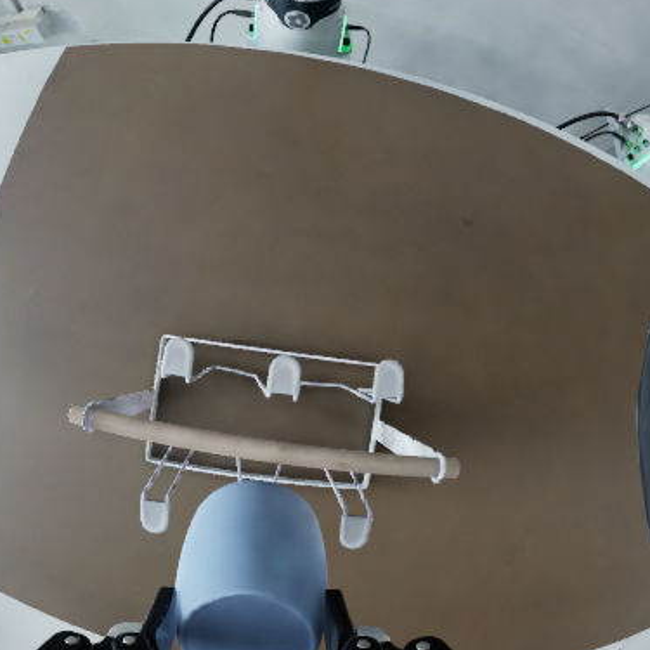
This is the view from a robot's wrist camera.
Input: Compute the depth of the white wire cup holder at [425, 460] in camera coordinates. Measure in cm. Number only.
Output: 23.7
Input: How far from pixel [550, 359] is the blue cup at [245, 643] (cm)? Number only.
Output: 46.8
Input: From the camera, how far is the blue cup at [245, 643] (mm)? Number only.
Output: 112
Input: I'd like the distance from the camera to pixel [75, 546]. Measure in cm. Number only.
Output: 34.6
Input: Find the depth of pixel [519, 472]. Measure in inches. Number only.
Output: 17.0
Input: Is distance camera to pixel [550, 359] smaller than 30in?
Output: yes
